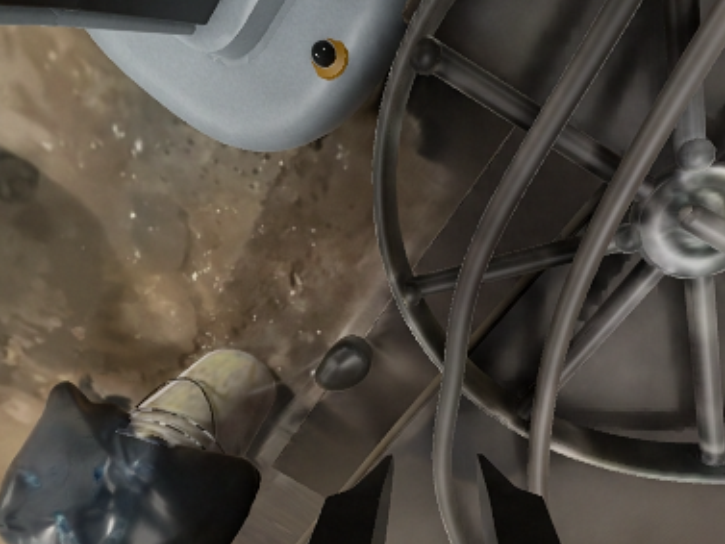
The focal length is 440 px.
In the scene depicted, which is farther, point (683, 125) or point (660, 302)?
point (660, 302)

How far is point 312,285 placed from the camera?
47.78 inches

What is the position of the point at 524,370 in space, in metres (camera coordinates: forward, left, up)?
(0.134, -0.054, -0.032)

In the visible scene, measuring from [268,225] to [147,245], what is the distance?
1.182ft

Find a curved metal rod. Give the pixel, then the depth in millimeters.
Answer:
(566, 310), 100 millimeters

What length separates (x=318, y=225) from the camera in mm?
1141

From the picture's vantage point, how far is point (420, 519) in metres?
0.171

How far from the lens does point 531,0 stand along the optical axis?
96 mm

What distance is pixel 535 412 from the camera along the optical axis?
11.6 cm

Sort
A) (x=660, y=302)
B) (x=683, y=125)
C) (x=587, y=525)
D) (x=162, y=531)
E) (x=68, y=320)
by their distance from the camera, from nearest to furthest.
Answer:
1. (x=683, y=125)
2. (x=660, y=302)
3. (x=587, y=525)
4. (x=162, y=531)
5. (x=68, y=320)

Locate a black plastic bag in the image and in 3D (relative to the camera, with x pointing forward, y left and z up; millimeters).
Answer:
(135, 535), at (908, 404, -489)

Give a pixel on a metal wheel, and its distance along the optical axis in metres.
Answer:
(706,227), 0.081 metres

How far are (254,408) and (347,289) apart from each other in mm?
411

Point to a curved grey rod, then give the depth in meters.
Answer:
(589, 56), 0.078 meters

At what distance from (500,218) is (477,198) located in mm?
699

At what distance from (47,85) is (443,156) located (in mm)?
971

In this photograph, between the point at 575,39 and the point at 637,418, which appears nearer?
the point at 575,39

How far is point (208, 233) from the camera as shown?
1.238 meters

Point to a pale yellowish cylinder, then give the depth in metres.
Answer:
(239,398), 1.217 metres

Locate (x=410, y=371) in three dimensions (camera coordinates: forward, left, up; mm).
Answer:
(937, -116, -214)

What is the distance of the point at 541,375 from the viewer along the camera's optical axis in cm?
11.1

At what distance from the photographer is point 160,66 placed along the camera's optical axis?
81.4 cm
